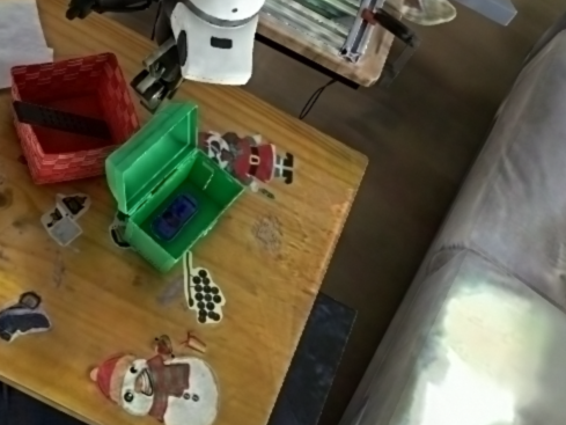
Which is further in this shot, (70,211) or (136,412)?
(70,211)

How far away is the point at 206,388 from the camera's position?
1.159 m

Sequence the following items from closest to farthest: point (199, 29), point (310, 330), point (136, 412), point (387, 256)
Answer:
point (199, 29), point (136, 412), point (310, 330), point (387, 256)

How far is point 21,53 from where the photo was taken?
1258mm

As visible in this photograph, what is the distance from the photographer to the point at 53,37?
1288mm

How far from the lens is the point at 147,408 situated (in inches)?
44.32

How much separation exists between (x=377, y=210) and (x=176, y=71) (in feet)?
5.043

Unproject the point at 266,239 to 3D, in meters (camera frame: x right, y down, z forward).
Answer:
(-0.021, 0.034, 1.270)

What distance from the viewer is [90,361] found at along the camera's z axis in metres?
1.126

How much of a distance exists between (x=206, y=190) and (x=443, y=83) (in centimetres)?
162.4

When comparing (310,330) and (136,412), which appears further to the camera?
(310,330)

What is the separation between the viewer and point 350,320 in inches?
73.91

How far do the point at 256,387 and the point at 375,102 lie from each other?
1.570 metres

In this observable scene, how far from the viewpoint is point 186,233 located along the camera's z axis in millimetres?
1232

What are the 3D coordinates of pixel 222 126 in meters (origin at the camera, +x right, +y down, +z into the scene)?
(-0.081, -0.115, 1.319)

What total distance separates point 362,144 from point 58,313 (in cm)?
153.4

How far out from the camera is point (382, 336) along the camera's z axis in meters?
2.346
